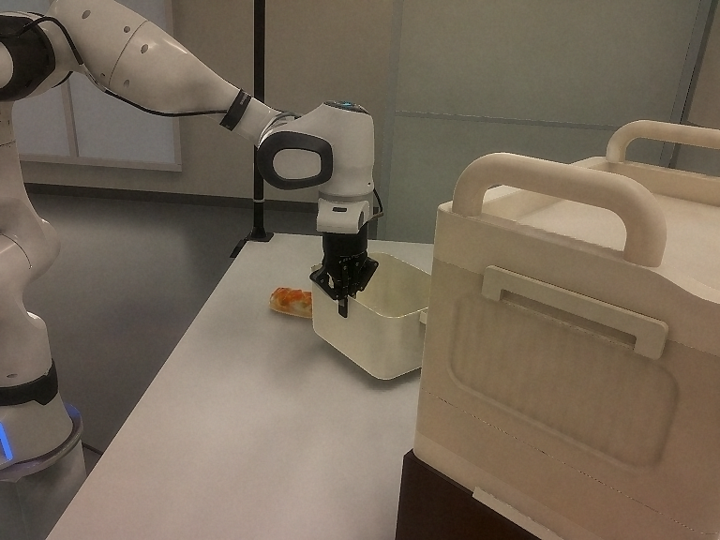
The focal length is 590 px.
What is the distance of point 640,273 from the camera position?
0.376 m

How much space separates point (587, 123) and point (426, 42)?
620 mm

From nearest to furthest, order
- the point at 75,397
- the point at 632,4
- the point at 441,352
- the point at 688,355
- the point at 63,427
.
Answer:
the point at 688,355, the point at 441,352, the point at 63,427, the point at 632,4, the point at 75,397

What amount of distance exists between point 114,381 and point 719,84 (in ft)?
7.696

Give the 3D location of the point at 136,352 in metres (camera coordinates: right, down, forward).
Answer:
(-0.948, 0.352, 2.508)

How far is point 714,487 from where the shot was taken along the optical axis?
381 mm

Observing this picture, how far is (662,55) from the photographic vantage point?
1938mm

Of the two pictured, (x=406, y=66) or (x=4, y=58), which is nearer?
(x=4, y=58)

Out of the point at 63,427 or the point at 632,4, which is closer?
the point at 63,427

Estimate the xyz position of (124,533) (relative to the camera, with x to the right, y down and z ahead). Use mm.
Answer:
(-287, 322, 721)

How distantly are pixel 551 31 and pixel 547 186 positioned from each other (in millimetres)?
1764

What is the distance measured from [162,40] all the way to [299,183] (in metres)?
0.266

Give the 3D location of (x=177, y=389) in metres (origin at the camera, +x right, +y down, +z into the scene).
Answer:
(-0.308, 0.202, 1.001)

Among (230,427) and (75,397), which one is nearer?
(230,427)

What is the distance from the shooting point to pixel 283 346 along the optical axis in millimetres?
1150

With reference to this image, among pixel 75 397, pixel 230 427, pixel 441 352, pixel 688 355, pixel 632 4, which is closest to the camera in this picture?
pixel 688 355

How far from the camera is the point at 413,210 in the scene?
2.206 meters

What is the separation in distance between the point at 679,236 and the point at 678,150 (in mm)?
1746

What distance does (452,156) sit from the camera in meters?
2.118

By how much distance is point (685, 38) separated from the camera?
6.276ft

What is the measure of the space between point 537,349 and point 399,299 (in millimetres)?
750

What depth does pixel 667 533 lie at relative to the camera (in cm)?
41.1

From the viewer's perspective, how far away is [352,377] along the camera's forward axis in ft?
3.492
